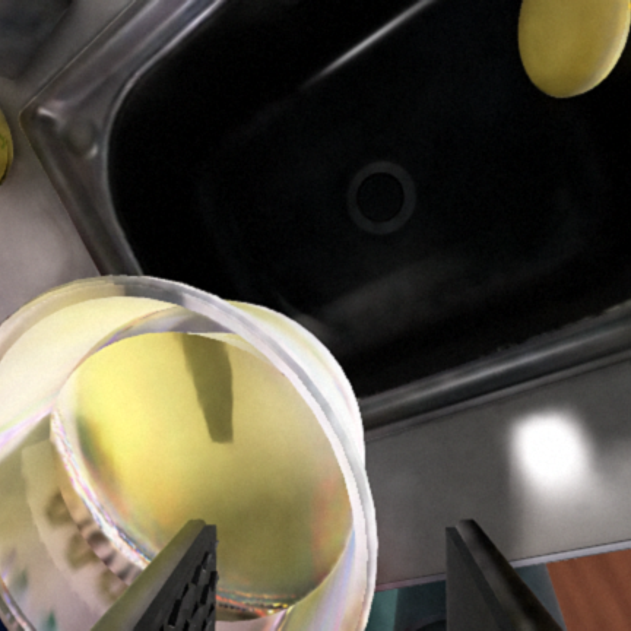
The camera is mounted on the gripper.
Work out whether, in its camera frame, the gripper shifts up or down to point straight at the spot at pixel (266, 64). Up
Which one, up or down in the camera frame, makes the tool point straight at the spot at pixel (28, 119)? Up
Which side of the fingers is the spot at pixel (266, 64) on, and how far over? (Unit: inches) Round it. 3 in to the left
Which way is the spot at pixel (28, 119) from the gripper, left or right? Left
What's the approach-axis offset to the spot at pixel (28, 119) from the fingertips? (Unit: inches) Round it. 9 in
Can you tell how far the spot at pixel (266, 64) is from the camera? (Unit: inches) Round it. 13 in
